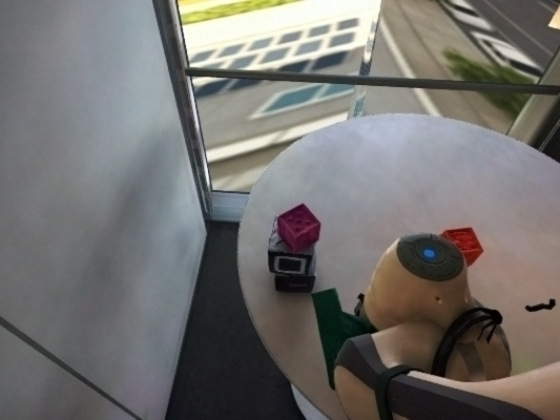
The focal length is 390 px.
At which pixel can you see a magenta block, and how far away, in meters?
(301, 219), 0.672 meters

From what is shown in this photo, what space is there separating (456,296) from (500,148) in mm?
857

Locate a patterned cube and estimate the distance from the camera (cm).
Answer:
(283, 254), 69.8 cm

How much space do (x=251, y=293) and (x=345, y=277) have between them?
0.661 ft

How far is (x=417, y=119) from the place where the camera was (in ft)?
3.824

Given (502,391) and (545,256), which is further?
(545,256)

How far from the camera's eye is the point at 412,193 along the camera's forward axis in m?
0.986

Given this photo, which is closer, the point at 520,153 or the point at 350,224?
the point at 350,224

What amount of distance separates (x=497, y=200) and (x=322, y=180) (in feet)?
1.417

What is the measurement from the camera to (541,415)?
0.223 m

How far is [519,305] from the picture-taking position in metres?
0.806

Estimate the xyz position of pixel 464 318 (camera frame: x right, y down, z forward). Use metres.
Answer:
(0.184, 0.108, 0.393)

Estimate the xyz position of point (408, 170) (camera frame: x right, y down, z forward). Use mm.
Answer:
(337, -103, 1036)

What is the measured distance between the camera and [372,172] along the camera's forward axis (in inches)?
40.53

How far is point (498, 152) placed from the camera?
3.546ft

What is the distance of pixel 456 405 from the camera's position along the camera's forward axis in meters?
0.263

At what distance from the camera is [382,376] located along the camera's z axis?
33.8 centimetres

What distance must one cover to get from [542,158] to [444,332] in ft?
3.003

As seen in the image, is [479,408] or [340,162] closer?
[479,408]
